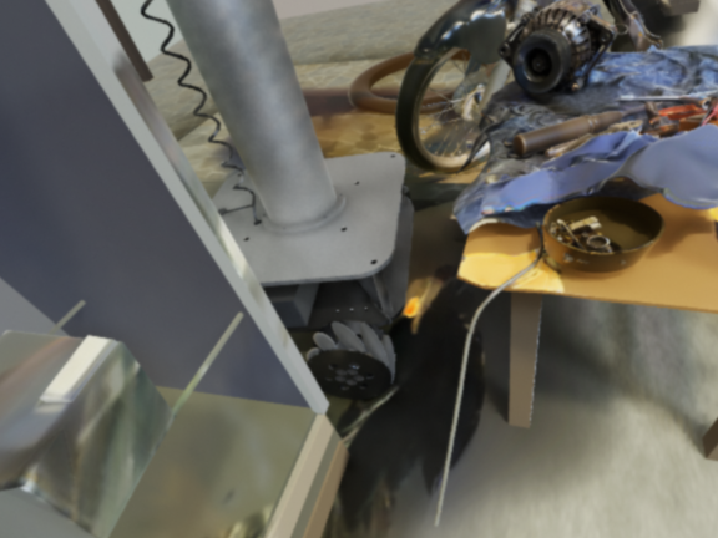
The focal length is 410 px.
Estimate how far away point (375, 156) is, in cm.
107.6
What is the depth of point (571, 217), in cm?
47.8
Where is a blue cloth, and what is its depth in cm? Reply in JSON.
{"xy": [694, 163], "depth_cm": 40.0}
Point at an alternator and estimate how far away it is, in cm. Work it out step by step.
Location: (570, 40)
Edges: (521, 17), (591, 70)
Apparent size = sqrt((591 - 521)^2 + (70 - 17)^2) = 88 px
True size: about 15.3 cm
Depth = focal length * true size / apparent size = 410 * 15.3 / 88 = 71.3 cm
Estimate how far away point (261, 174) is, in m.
0.81
